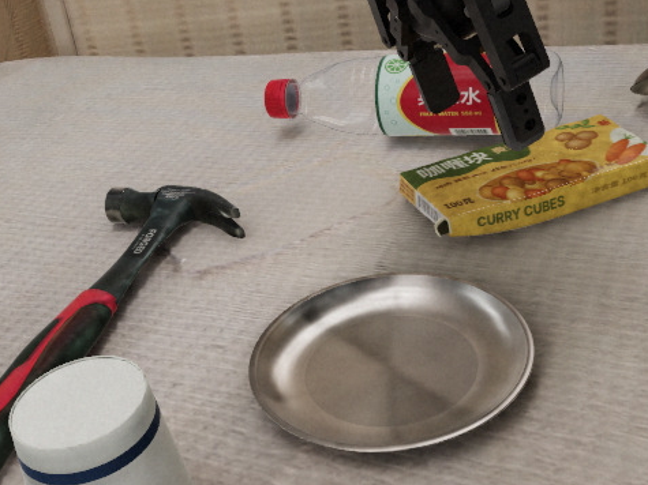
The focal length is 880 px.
[INFO] sensor-to-round steel dish at (427, 343) distance: 454 millimeters
[INFO] the point at (409, 316) depth: 476 millimeters
[INFO] the white container at (116, 433) camera depth: 306 millimeters
[INFO] nearest to cam (the point at (557, 15)|the point at (293, 241)): The point at (293, 241)
[INFO] distance between the point at (293, 241) and the point at (394, 192): 85 millimeters
[INFO] the point at (394, 192) depth from viewpoint: 606 millimeters
